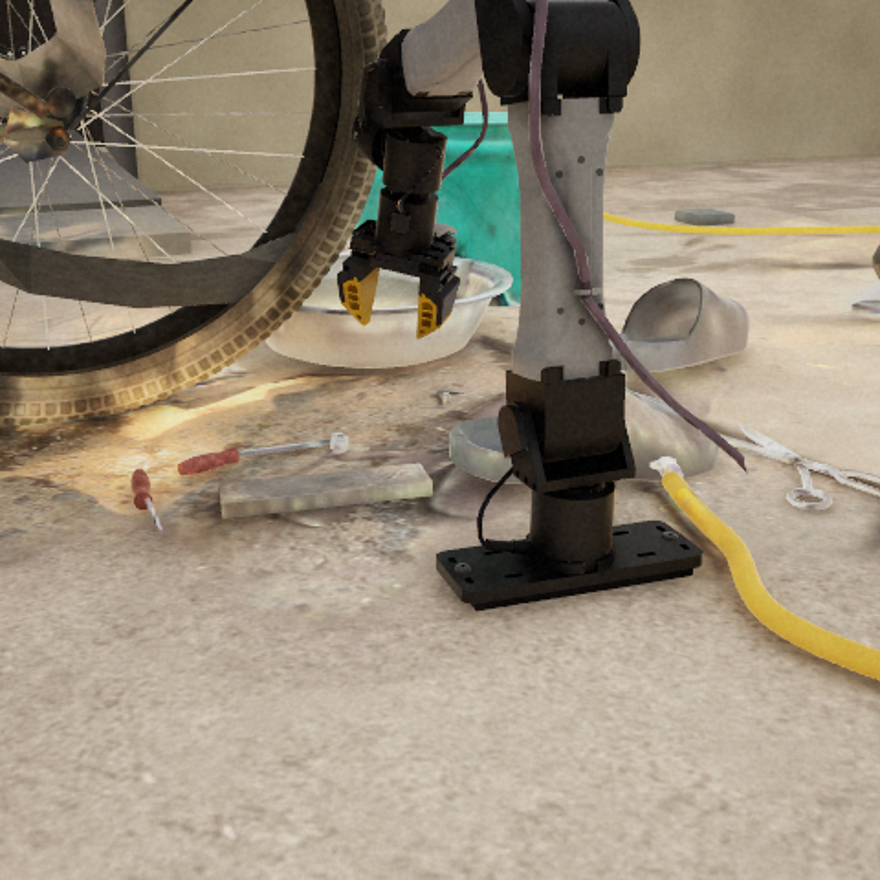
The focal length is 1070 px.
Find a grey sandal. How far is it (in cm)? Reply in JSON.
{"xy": [675, 327], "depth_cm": 141.2}
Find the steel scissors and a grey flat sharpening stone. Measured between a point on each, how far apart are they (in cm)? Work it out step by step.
Steel scissors: pixel (769, 448), depth ~ 106.2 cm
Grey flat sharpening stone: pixel (338, 492), depth ~ 95.2 cm
Gap across the image ~ 42.7 cm
Depth gap = 106.2 - 95.2 = 11.0 cm
Straight-line distance = sqrt(gap across the image**2 + depth gap**2) = sqrt(42.7**2 + 11.0**2) = 44.1 cm
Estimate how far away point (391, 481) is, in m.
0.973
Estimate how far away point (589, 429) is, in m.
0.779
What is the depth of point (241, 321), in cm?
121.4
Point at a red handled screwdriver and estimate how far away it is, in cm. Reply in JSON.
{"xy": [191, 464], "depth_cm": 101.8}
